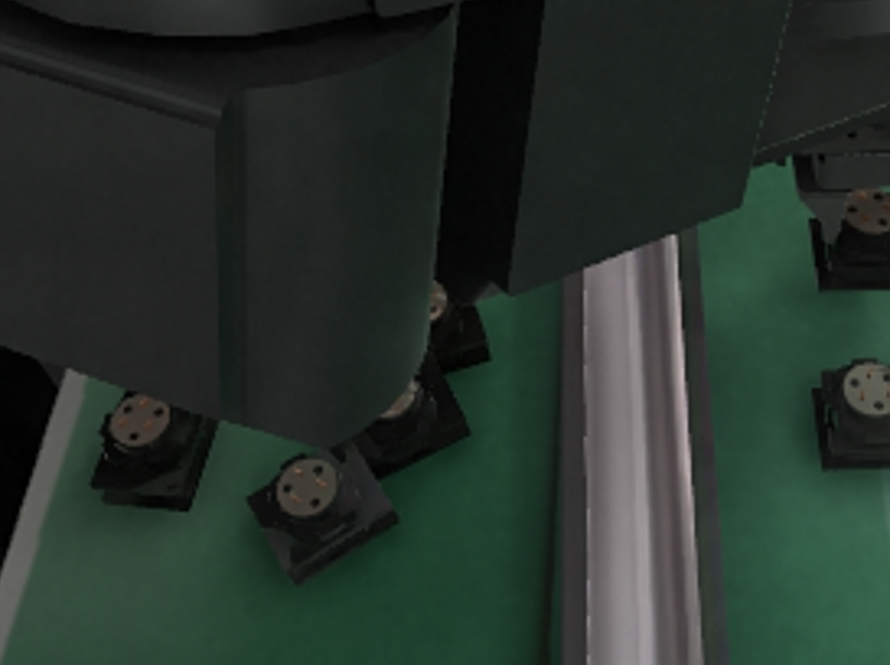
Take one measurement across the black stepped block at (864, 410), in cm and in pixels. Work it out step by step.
Real size: about 5.1 cm
Edge pixels: (860, 358), (870, 469)
Apparent size = sqrt((870 - 860)^2 + (469 - 358)^2) = 111 px
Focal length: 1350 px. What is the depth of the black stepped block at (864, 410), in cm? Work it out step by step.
Distance from the camera = focal length * real size / apparent size = 1350 * 5.1 / 111 = 62.0 cm
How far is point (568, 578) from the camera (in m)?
0.538
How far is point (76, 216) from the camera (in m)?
0.226
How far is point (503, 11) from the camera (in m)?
0.265
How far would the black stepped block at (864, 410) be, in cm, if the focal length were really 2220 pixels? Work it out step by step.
Distance from the camera = focal length * real size / apparent size = 2220 * 5.1 / 111 = 102.0 cm
